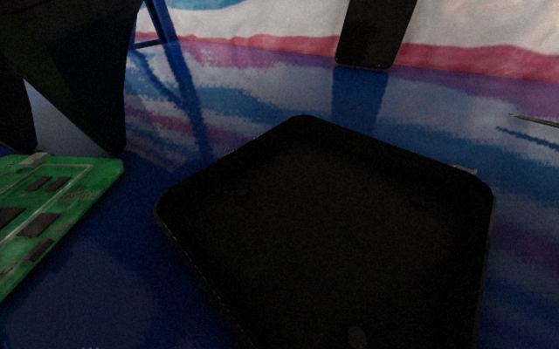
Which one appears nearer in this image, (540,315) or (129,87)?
(540,315)

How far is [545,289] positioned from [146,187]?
186 mm

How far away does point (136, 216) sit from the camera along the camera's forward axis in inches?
3.81

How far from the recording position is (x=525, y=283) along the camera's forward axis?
0.228ft

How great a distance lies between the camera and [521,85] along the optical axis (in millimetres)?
200

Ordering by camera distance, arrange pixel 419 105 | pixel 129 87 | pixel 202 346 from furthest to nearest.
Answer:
pixel 129 87 > pixel 419 105 > pixel 202 346

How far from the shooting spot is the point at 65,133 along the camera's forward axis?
0.526ft

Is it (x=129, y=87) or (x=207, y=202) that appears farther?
(x=129, y=87)

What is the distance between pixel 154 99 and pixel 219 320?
22.6 cm

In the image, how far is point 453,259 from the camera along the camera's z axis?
0.242ft

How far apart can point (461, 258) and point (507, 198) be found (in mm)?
60

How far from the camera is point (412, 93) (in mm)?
194

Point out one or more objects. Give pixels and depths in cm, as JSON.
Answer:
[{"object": "black router body shell", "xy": [254, 217], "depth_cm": 9.1}]

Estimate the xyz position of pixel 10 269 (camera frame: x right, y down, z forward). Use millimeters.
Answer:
(-108, 38, 75)

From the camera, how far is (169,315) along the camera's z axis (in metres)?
0.066

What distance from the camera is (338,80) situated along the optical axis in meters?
0.229

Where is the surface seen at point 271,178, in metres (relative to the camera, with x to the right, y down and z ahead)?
(-0.005, 0.002, 0.109)

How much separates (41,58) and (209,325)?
0.129 metres
